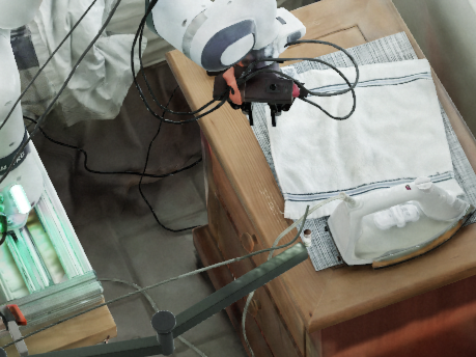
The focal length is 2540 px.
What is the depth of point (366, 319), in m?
4.343
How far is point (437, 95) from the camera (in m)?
4.490
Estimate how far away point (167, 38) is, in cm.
412.5
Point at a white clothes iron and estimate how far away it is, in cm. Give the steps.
Pixel: (434, 219)
Opposite edges: (330, 236), (475, 208)
Apparent span = √((475 − 330)² + (236 − 208)²) = 148 px
Real span ≈ 26.0 cm
Distance from the camera = focal length × real span ÷ apparent span = 2540 × 26.0 ÷ 148 = 446.2 cm
